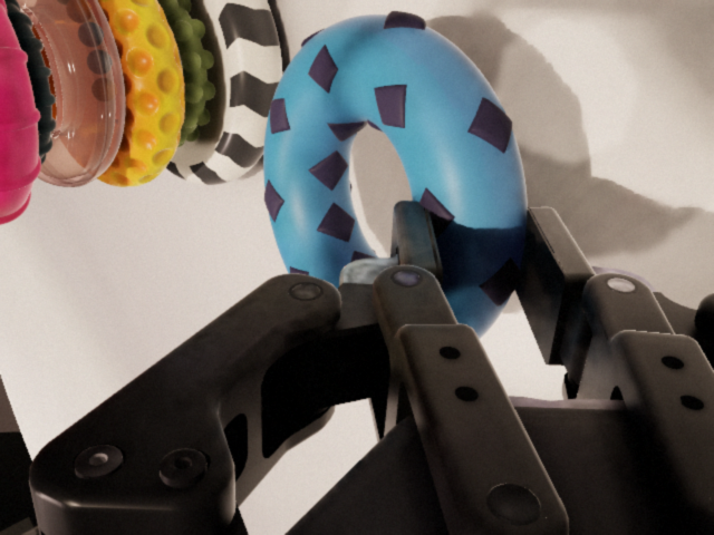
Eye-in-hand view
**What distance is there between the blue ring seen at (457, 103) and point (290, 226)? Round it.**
roughly 3 inches

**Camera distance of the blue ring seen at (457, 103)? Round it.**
roughly 6 inches

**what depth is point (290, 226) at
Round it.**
roughly 8 inches

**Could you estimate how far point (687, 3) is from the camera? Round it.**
roughly 7 inches

